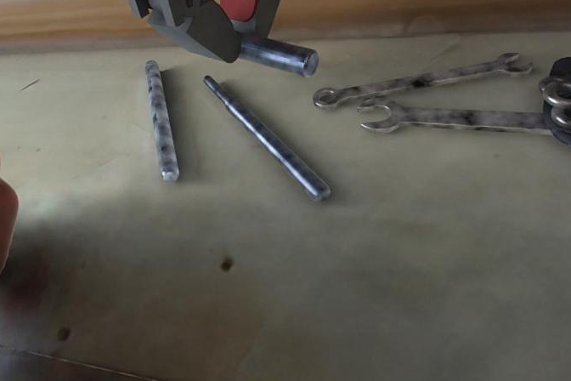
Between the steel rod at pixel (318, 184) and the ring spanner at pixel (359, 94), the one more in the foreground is the steel rod.
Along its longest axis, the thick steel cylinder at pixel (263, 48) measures 2.1 inches.
